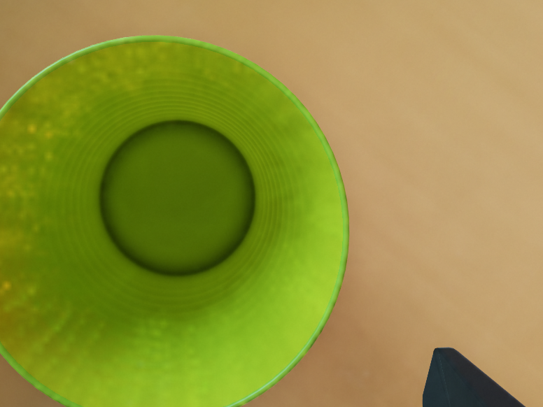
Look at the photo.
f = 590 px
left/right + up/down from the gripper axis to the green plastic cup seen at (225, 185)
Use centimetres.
right: 1.2, down: 2.1
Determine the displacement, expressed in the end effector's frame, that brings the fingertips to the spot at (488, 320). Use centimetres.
right: 10.0, down: 6.3, forward: 7.4
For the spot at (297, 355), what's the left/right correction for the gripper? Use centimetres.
right: 2.5
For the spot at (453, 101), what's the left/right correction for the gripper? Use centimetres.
right: 8.8
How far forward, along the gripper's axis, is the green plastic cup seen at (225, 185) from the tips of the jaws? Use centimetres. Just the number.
9.4
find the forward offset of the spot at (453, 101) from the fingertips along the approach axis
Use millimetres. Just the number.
110
